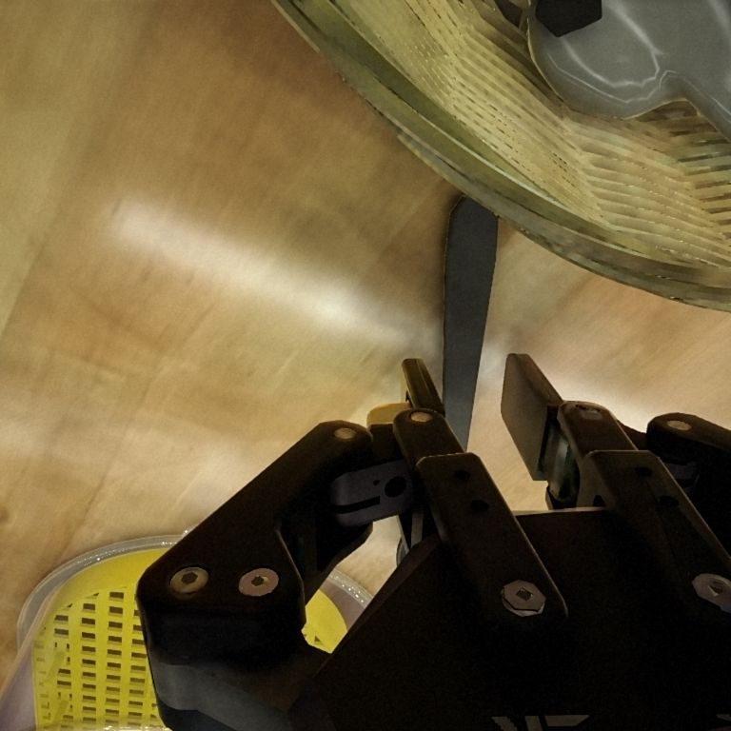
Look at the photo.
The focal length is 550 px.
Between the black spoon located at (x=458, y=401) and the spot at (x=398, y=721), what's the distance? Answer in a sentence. My estimate is 11.5 cm.
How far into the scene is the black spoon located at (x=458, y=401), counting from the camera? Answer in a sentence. Its depth is about 17.1 cm.
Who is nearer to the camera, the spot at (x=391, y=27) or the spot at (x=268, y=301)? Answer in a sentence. Pretty sure it's the spot at (x=391, y=27).
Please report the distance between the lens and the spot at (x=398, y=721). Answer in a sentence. The camera is 6.2 cm from the spot at (x=398, y=721).
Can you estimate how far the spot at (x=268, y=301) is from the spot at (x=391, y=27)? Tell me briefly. Straight line: 9.3 cm.
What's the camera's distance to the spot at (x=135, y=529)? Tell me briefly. Roughly 21.7 cm from the viewpoint.
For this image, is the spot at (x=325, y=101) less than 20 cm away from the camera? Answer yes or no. Yes
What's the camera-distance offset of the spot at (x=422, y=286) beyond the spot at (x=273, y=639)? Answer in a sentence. It's 8.5 cm deeper.
